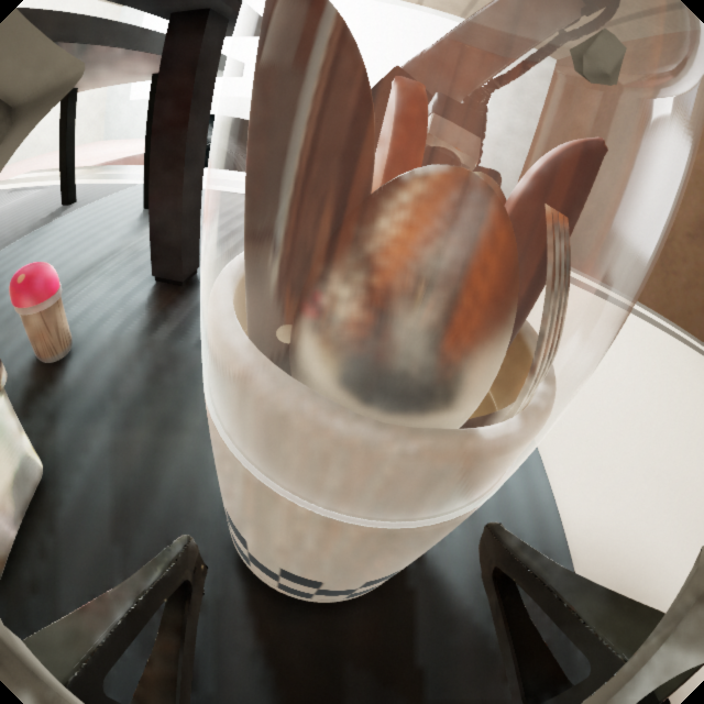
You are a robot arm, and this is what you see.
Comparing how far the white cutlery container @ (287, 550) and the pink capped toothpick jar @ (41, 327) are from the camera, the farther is the pink capped toothpick jar.
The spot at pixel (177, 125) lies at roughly 23.6 centimeters from the camera.
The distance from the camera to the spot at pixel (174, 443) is 19.9 centimeters.
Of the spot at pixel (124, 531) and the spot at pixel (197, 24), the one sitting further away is the spot at pixel (197, 24).
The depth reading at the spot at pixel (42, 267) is 17.8 centimeters.
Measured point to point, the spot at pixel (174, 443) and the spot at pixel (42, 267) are 18.3 centimeters apart.
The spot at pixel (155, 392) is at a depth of 22.7 centimeters.
